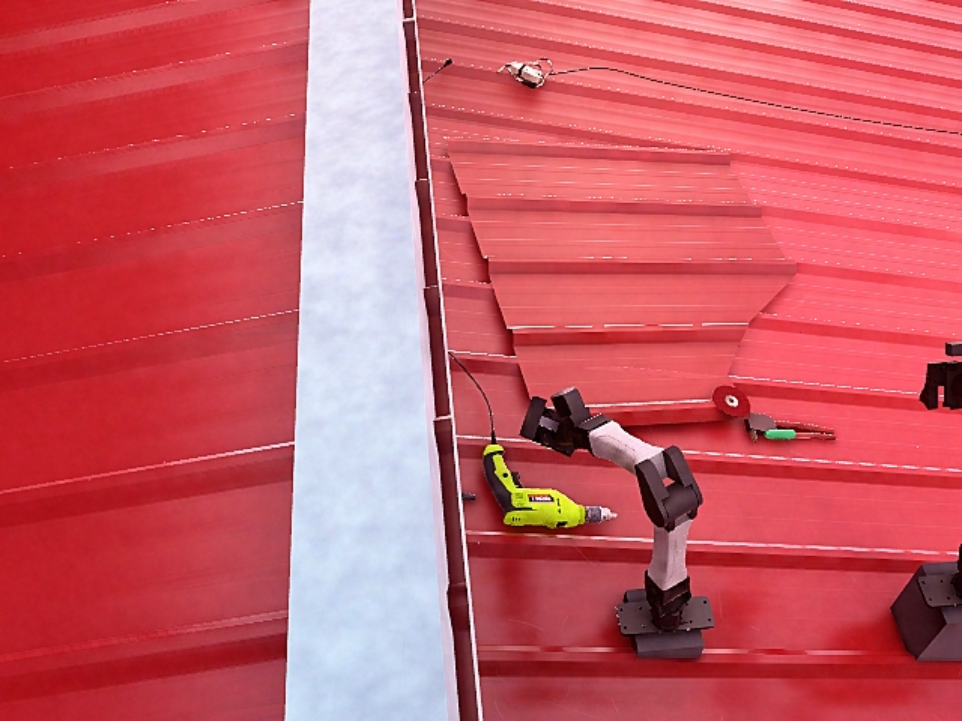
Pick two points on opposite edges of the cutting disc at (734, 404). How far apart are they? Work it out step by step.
True size ≈ 10.2 cm
Endpoints: (717, 387), (745, 415)
Apparent size = √((745 - 717)² + (415 - 387)²) = 40 px
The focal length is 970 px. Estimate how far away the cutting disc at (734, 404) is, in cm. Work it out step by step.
Distance from the camera = focal length · true size / apparent size = 970 · 10.2 / 40 = 247.3 cm
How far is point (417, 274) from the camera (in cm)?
148.9
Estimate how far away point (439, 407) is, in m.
1.416
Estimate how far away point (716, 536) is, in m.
2.306
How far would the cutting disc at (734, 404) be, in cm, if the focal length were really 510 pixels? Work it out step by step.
Distance from the camera = focal length · true size / apparent size = 510 · 10.2 / 40 = 130.1 cm
